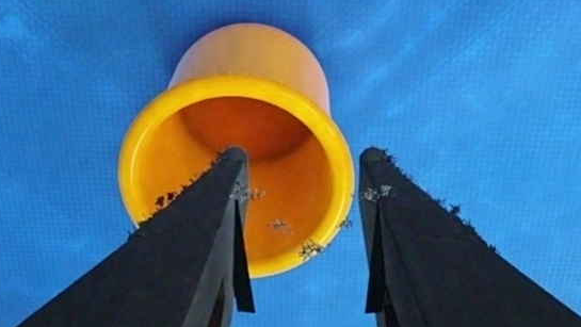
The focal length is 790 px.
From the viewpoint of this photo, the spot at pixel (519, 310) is 10.1 centimeters away.
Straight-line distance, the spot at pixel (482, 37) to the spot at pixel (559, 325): 16.3 centimeters.
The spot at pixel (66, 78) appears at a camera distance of 25.7 centimeters.
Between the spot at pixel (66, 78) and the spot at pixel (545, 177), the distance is 16.4 centimeters.
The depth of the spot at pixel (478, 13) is 24.3 centimeters.
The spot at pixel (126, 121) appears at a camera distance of 26.5 centimeters.
